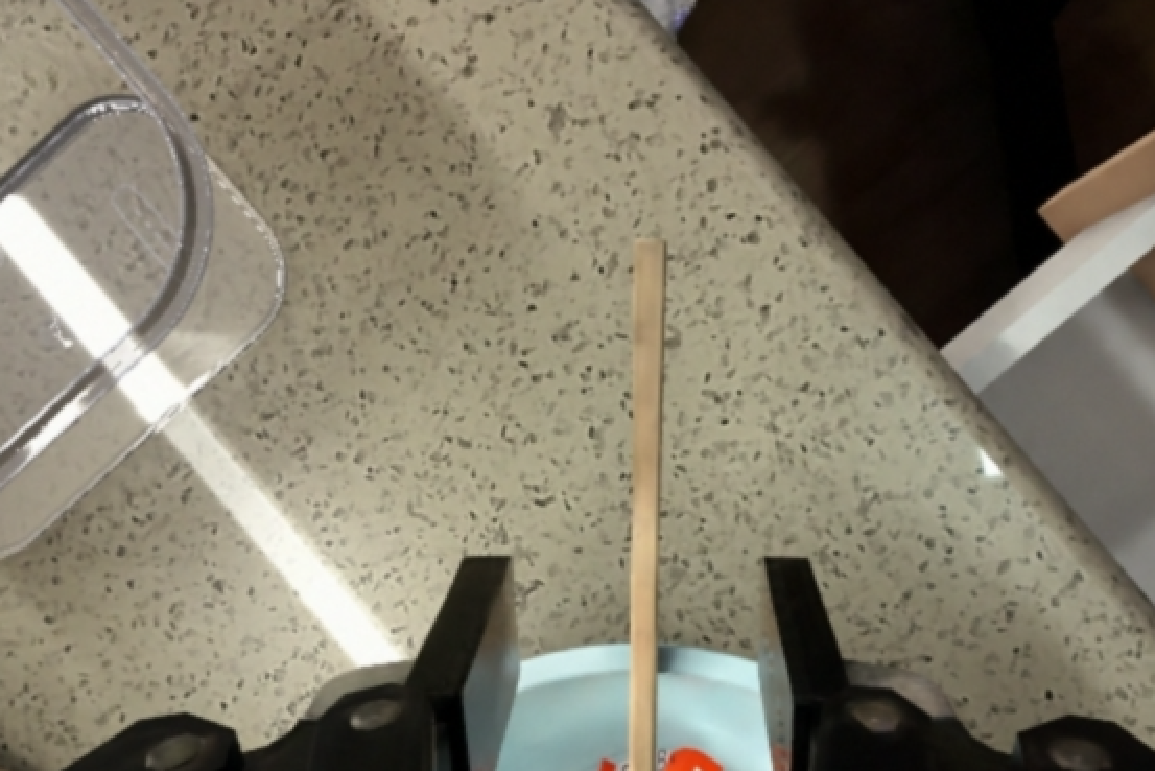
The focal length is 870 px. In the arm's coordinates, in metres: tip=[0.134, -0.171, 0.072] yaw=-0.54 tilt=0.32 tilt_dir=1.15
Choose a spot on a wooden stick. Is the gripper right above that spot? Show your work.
Wooden stick: at (646, 617)
Going straight down, the gripper lands at: (651, 559)
Error right in the picture ≈ -0.001 m
Error up in the picture ≈ -0.014 m
Picture right, in the arm's axes = (cos(yaw), sin(yaw)) = (cos(-0.54), sin(-0.54)) = (0.858, -0.514)
Picture up, in the arm's axes = (-sin(yaw), cos(yaw)) = (0.514, 0.858)
Move = error right × picture right + error up × picture up = -0.001 × (0.858, -0.514) + (-0.014) × (0.514, 0.858) = (-0.008, -0.011) m
Target = tip + move = (0.134, -0.171) + (-0.008, -0.011) = (0.126, -0.182) m
Distance to move = √((-0.008)² + (-0.011)²) = 0.014 m
Lined up (within 0.02 m)? 0.014 < 0.02, so yes
